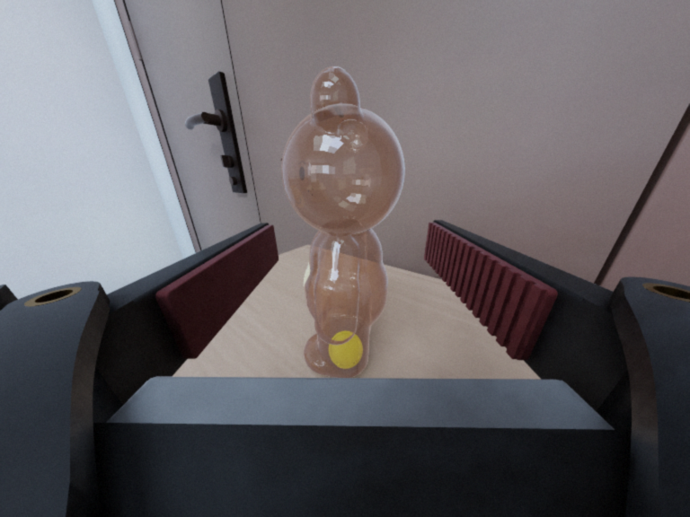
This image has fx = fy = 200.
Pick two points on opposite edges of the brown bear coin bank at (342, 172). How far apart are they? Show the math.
Physical span ≈ 16.8 cm
Opposite edges: (329, 66), (367, 364)
Span in pixels = sqrt((367 - 329)^2 + (364 - 66)^2) = 300 px
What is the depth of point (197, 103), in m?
0.598
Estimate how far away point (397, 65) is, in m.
0.253
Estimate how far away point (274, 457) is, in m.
0.018
